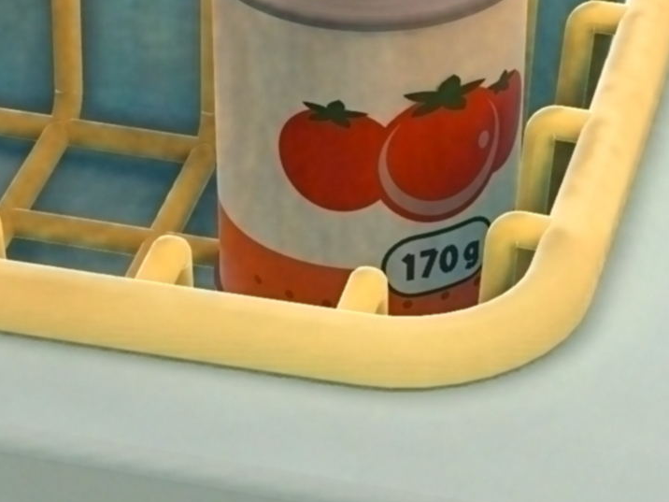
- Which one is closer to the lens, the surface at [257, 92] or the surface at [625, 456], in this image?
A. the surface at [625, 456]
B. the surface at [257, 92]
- A.
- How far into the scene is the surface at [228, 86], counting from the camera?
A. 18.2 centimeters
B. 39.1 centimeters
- B.
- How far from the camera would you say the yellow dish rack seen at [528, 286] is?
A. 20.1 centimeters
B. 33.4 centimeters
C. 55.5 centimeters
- B.
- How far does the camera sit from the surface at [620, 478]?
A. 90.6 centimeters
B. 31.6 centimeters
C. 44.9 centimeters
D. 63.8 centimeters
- B.
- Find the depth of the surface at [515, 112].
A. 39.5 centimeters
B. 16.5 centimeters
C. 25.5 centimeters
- A.
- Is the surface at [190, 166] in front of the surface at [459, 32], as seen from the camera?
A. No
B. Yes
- A.
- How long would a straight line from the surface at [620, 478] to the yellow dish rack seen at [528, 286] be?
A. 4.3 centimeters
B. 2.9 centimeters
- B.
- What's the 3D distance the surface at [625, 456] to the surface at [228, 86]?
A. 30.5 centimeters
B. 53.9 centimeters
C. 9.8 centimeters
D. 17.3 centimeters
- C.
